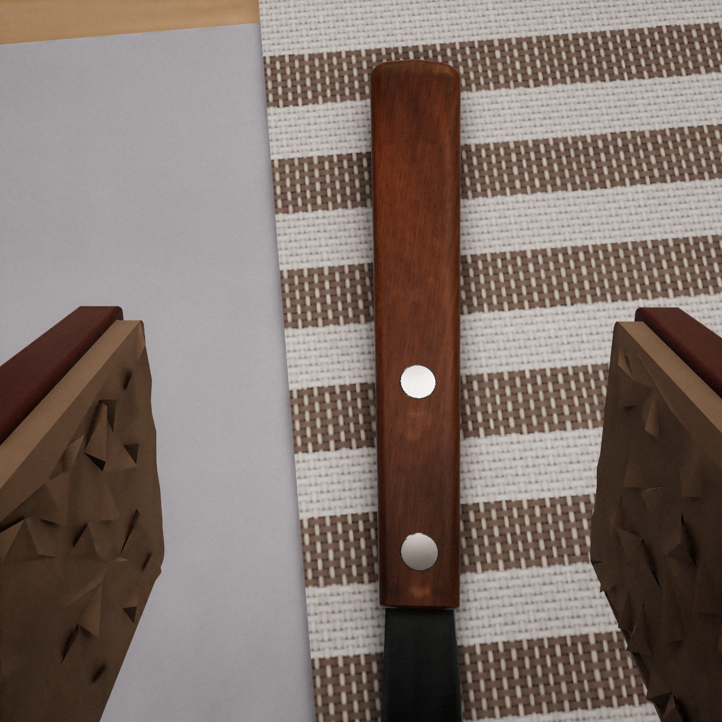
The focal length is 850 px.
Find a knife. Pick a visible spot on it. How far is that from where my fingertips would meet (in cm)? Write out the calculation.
Where the fingertips would meet: at (377, 443), depth: about 7.2 cm
Knife: at (418, 458), depth: about 13.8 cm
Ahead = object depth - fingertip depth = 13.8 - 7.2 = 6.6 cm
Right of the fingertips: about 0.8 cm
Down from the fingertips: about 0.9 cm
Total distance = sqrt(ahead^2 + right^2 + down^2) = sqrt(6.6^2 + 0.8^2 + 0.9^2) = 6.7 cm
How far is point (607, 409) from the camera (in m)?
0.07
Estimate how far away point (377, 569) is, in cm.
14.6
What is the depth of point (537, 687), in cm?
14.1
